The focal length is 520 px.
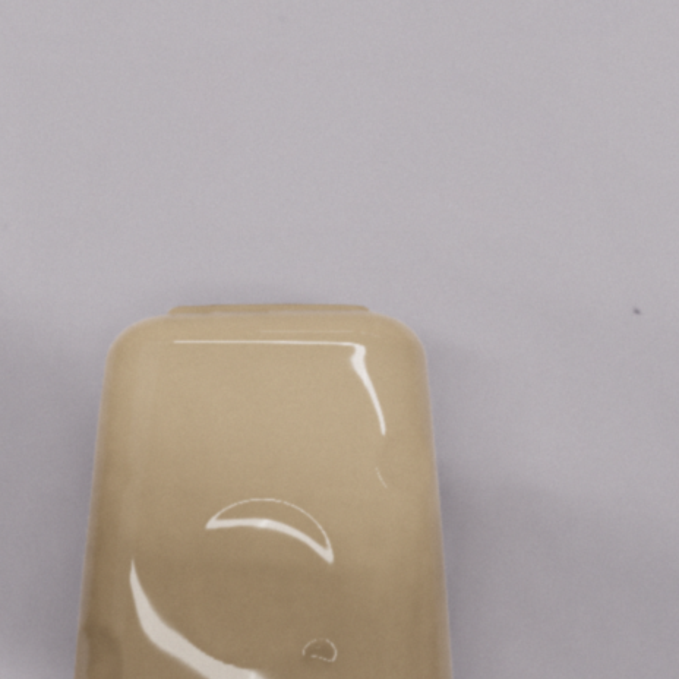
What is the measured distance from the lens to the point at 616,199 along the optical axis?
9.10 inches

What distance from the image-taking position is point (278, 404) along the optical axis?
0.368 feet

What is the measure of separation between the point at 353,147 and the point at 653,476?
0.604 ft

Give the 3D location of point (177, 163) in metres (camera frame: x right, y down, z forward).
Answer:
(-0.071, -0.077, 0.236)

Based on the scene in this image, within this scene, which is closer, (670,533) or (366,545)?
(366,545)

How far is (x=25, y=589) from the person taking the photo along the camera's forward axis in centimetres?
17.7

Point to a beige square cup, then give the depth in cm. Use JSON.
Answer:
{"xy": [318, 553], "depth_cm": 10.3}

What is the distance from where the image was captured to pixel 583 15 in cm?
26.5

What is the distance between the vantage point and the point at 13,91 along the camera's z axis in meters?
0.248

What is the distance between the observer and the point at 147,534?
0.339 ft

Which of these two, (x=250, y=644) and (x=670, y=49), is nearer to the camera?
(x=250, y=644)

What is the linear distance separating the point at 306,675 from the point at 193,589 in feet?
0.091

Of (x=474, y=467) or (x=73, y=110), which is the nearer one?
(x=474, y=467)

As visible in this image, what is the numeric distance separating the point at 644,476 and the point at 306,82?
0.730 feet

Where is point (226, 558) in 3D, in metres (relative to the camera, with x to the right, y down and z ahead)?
(-0.023, 0.045, 0.103)

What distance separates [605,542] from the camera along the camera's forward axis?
0.183 m

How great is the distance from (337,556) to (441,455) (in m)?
0.099

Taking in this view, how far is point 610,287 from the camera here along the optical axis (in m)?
0.217
